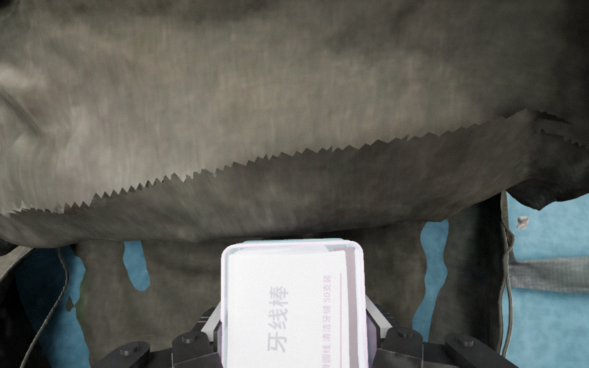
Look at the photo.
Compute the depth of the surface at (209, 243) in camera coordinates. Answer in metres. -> 0.195 metres
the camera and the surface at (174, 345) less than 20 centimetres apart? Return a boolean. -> true
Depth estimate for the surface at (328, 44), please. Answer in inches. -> 3.7 inches
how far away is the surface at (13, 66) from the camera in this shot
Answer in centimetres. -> 10.3 centimetres
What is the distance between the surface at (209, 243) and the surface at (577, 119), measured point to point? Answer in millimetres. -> 198 millimetres
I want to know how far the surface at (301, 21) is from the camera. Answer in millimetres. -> 94 millimetres
